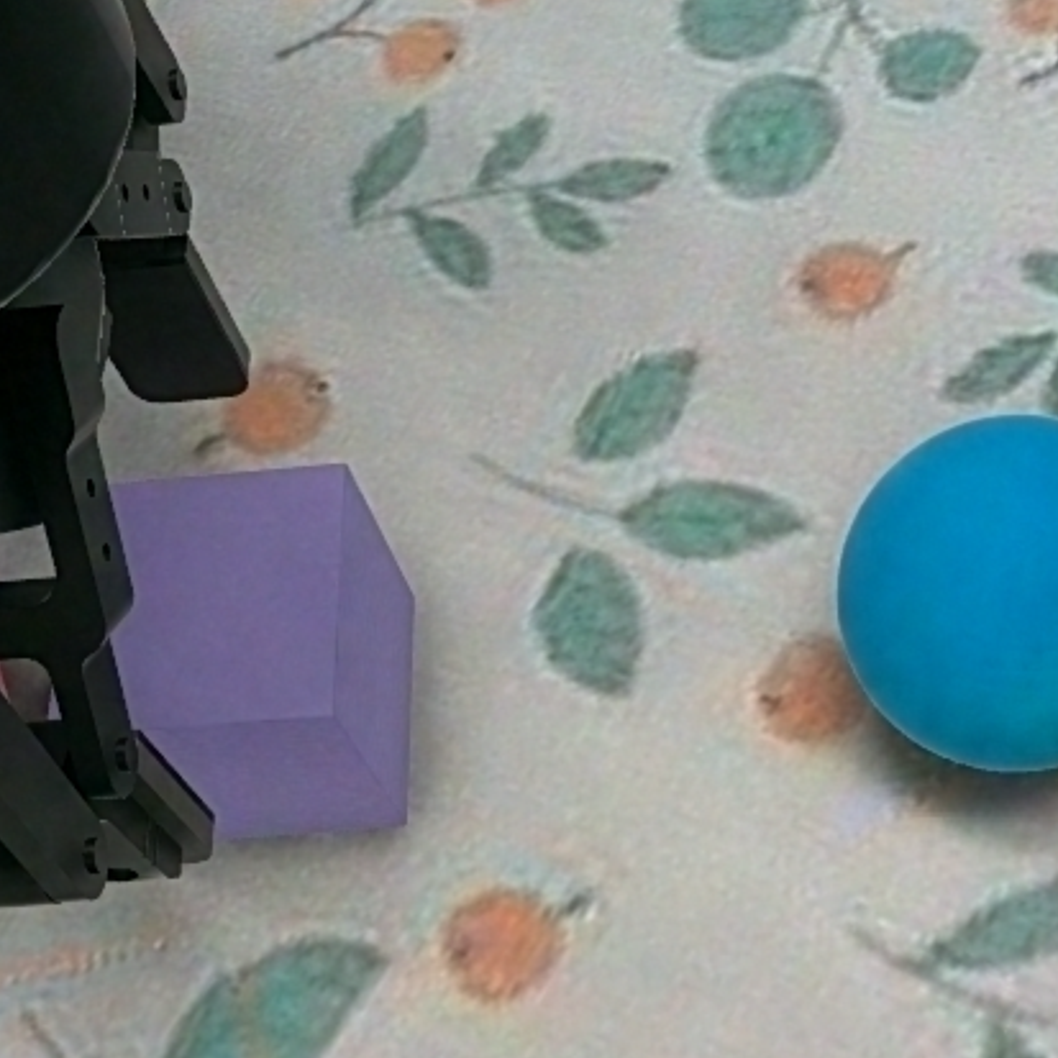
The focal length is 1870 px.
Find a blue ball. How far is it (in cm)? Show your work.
Location: (974, 536)
Opposite edges: (1018, 412), (1018, 770)
Span in pixels = 770 - 412 = 358 px
Real span ≈ 6.1 cm
Depth = focal length · real span / span in pixels = 1870 · 6.1 / 358 = 31.9 cm
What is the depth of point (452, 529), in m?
0.386
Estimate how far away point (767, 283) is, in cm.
40.3
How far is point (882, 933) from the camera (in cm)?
34.0
